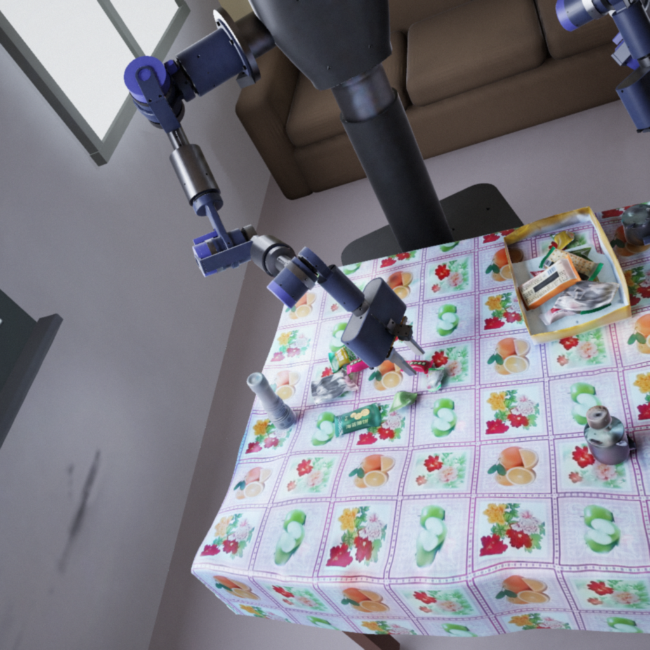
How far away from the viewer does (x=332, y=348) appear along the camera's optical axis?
1465 mm

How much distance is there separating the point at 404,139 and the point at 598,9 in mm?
633

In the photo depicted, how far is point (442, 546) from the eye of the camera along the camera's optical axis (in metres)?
1.00

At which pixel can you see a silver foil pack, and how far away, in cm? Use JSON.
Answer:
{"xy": [327, 391], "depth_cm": 135.7}

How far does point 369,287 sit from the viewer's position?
127.0 cm

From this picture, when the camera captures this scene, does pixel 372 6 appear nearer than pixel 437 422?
No

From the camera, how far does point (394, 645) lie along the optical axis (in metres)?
1.70

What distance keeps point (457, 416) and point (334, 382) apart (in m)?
0.28

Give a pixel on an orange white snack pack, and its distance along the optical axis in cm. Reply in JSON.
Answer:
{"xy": [565, 278], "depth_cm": 123.3}

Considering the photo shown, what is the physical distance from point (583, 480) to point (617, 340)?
0.965 ft

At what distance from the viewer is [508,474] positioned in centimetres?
107.9

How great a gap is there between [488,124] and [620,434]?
2240mm

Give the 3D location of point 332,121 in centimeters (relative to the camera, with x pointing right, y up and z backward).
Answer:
(3.7, 95.0, -301.0)

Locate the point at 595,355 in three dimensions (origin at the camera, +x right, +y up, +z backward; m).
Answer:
(0.492, -0.056, -1.174)

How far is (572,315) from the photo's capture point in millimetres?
1247

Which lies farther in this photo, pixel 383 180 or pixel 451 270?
pixel 383 180

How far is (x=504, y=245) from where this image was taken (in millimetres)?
1436

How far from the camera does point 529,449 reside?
1108 mm

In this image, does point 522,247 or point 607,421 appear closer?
point 607,421
